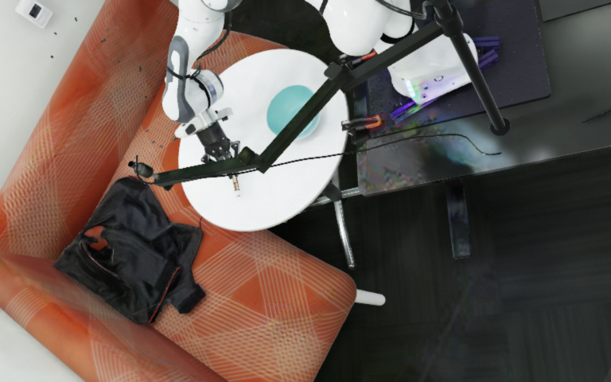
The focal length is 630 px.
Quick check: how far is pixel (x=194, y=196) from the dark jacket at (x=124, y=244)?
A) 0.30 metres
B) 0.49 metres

B)

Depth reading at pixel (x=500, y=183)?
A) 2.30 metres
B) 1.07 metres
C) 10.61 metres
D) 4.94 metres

A)

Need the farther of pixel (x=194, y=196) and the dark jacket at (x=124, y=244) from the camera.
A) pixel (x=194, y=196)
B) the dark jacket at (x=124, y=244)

B)

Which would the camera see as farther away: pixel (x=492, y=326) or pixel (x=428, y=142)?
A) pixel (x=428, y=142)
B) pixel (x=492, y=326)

B)

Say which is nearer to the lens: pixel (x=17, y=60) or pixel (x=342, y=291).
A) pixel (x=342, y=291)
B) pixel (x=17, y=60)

A)

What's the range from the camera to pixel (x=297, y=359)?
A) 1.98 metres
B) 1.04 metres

A)

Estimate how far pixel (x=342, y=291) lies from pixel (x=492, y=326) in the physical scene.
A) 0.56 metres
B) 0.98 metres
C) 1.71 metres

A)

